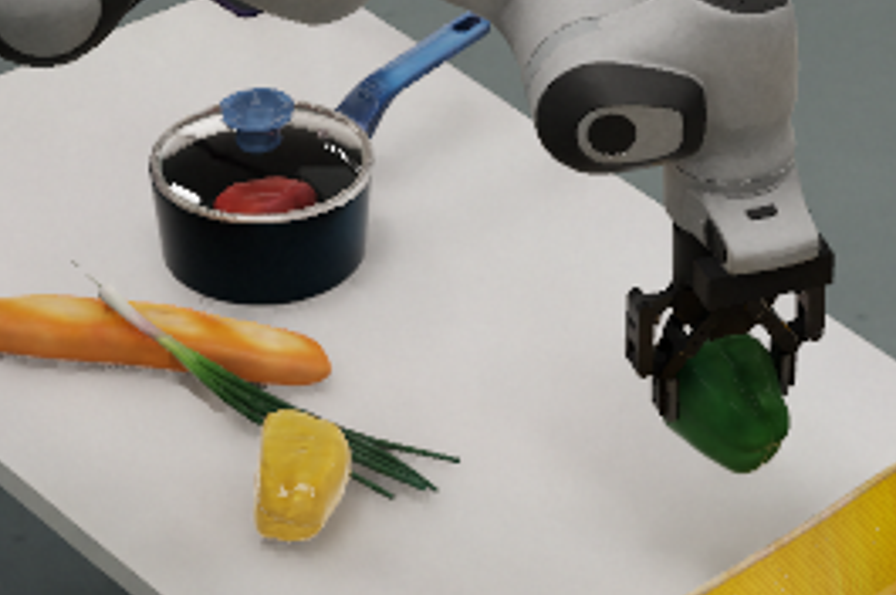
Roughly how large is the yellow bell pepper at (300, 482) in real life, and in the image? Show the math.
Real span ≈ 9.2 cm
Opposite edges: (293, 540), (310, 416)
Span in pixels = sqrt((310 - 293)^2 + (540 - 416)^2) = 125 px
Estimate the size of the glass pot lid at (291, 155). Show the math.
Real span ≈ 17.4 cm
Opposite edges: (149, 155), (374, 155)
Span in pixels = 374 - 149 = 225 px
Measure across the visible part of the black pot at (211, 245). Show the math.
Real span ≈ 16.1 cm
Opposite edges: (159, 246), (368, 240)
Span in pixels = sqrt((368 - 159)^2 + (246 - 240)^2) = 209 px
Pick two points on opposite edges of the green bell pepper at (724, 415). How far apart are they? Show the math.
Real span ≈ 8.5 cm
Opposite edges: (697, 452), (770, 355)
Span in pixels = sqrt((770 - 697)^2 + (452 - 355)^2) = 121 px
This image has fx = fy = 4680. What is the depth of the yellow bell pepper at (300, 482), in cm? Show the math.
Depth = focal length * real span / span in pixels = 4680 * 9.2 / 125 = 344.4 cm
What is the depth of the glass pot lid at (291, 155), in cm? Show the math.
Depth = focal length * real span / span in pixels = 4680 * 17.4 / 225 = 361.9 cm
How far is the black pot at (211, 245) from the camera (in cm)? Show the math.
Depth = focal length * real span / span in pixels = 4680 * 16.1 / 209 = 360.5 cm
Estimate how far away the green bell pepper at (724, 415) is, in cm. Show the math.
Depth = focal length * real span / span in pixels = 4680 * 8.5 / 121 = 328.8 cm
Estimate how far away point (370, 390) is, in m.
3.53
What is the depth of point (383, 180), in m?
3.76
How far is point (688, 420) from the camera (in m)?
3.23
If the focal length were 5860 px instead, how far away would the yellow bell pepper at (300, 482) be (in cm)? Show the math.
Depth = focal length * real span / span in pixels = 5860 * 9.2 / 125 = 431.3 cm
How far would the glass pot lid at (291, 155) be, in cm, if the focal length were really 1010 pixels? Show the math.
Depth = focal length * real span / span in pixels = 1010 * 17.4 / 225 = 78.1 cm
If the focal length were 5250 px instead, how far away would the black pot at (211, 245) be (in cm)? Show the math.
Depth = focal length * real span / span in pixels = 5250 * 16.1 / 209 = 404.4 cm
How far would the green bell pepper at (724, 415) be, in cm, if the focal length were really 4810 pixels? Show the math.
Depth = focal length * real span / span in pixels = 4810 * 8.5 / 121 = 337.9 cm
